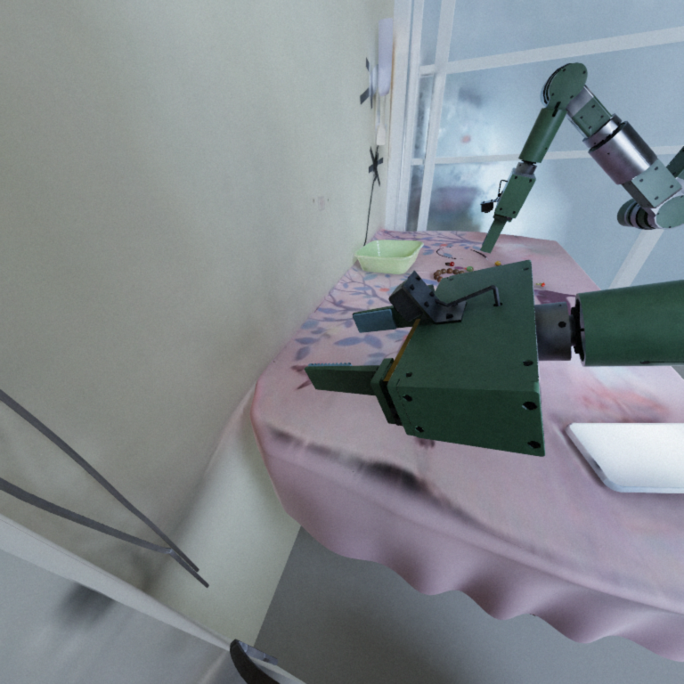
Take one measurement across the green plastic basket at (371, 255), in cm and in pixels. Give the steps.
Physical size ≈ 18.8 cm
Edge pixels: (354, 255), (416, 257)
Size in pixels = √((416 − 354)² + (257 − 255)²) = 62 px
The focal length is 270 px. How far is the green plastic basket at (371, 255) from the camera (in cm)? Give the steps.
Distance from the camera = focal length × physical size / size in pixels = 270 × 18.8 / 62 = 81.9 cm
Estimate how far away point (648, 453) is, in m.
0.29
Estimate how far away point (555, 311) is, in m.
0.15
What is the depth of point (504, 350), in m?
0.14
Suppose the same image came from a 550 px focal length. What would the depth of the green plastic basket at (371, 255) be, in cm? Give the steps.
Distance from the camera = focal length × physical size / size in pixels = 550 × 18.8 / 62 = 166.8 cm
